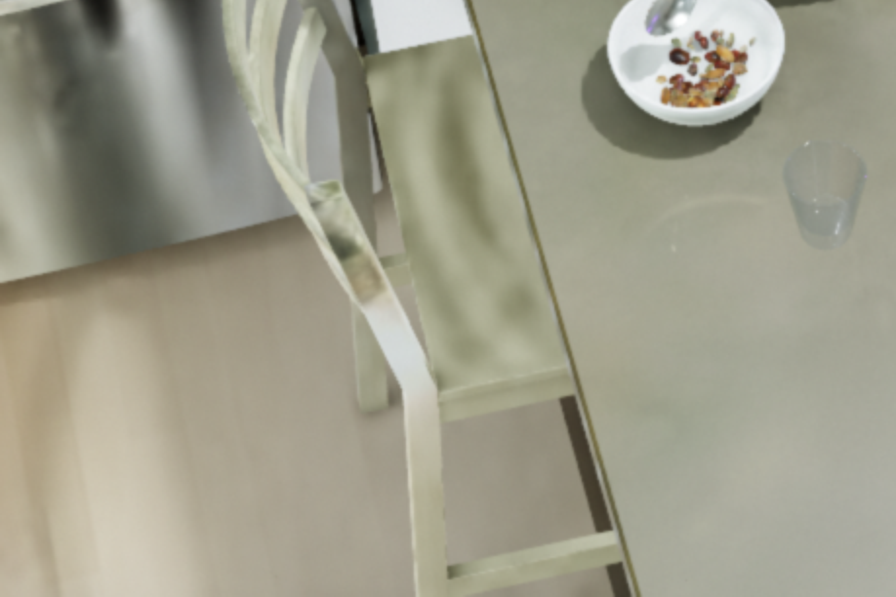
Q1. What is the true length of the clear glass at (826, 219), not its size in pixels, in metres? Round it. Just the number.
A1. 0.1

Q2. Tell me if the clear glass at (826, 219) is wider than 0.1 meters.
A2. No

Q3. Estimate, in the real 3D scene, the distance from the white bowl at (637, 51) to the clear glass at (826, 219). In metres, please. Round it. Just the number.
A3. 0.3

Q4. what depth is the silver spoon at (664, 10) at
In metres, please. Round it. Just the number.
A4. 3.5

